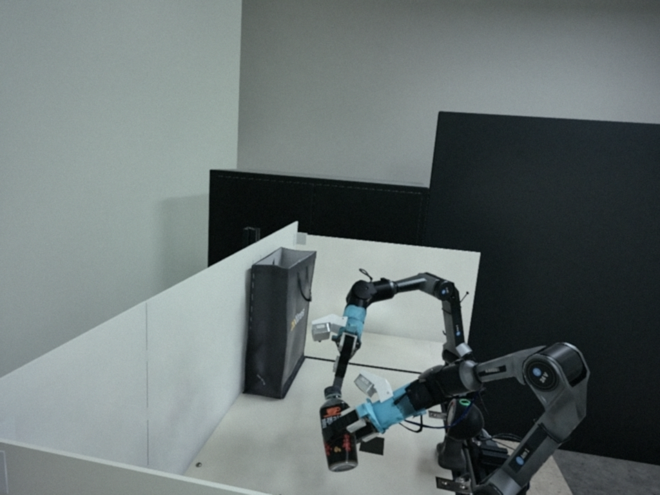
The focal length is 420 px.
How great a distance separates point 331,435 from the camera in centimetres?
83.3

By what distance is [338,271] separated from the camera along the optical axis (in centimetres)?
178.7

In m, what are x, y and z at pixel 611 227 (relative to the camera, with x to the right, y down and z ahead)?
(1.426, -0.103, 2.150)

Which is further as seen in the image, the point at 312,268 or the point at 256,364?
the point at 312,268

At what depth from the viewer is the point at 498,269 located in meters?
2.278

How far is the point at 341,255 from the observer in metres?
1.773

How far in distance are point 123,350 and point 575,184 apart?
2.200 metres

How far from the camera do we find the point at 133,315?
690 millimetres

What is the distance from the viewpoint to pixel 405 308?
1.767 m

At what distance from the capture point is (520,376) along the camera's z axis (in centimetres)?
70.0

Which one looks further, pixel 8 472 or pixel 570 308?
pixel 570 308

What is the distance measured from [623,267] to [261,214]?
1.869m

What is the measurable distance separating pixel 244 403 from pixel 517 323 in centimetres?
167.4

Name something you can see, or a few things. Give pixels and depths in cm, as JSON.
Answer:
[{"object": "dark grey bag", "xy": [264, 370], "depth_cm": 126.9}, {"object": "coffee bottle", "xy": [347, 455], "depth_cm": 83.5}]

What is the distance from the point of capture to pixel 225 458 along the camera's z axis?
1.000m

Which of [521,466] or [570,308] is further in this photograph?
[570,308]

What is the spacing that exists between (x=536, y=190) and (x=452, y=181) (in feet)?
1.379

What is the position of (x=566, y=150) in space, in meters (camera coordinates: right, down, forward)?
(1.182, -0.484, 2.117)
